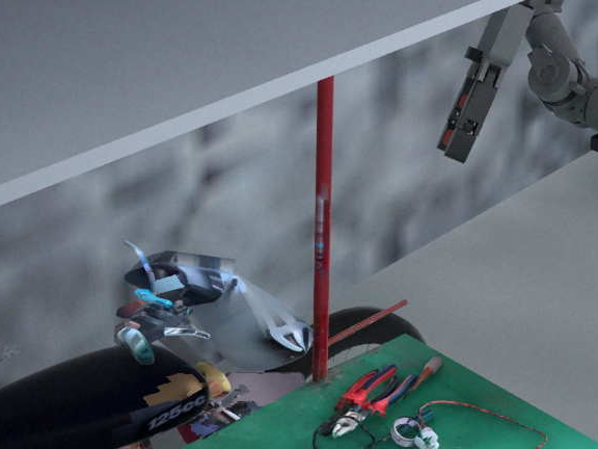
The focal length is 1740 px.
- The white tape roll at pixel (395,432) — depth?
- 2.96 metres.
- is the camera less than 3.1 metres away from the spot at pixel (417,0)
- Yes.
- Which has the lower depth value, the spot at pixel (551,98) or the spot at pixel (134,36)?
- The spot at pixel (134,36).
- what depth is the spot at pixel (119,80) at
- 1.74 metres.
